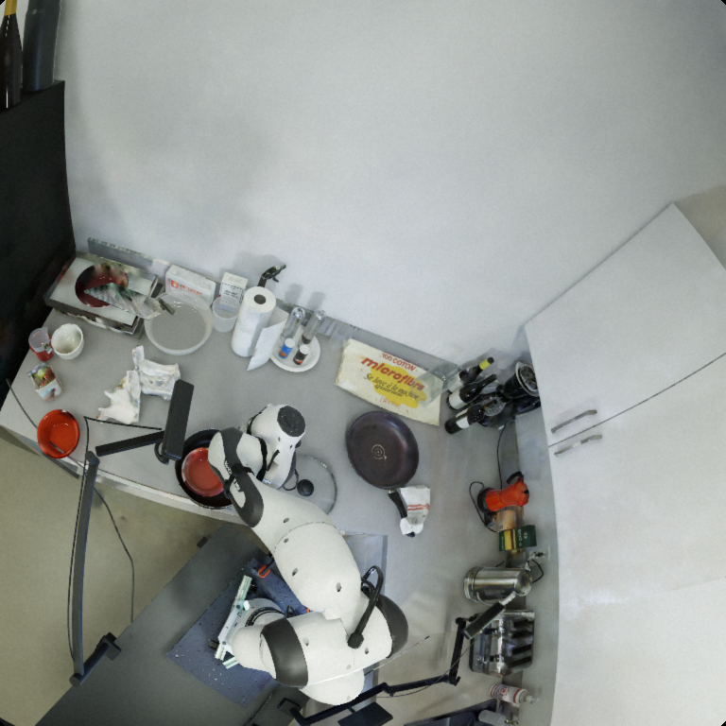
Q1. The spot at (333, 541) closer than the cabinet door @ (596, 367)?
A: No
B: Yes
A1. B: Yes

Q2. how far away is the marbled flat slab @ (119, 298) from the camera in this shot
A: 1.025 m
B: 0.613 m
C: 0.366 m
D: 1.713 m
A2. A: 1.025 m

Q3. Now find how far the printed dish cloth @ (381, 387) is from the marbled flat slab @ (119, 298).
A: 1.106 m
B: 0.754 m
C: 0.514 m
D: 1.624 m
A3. A: 1.106 m

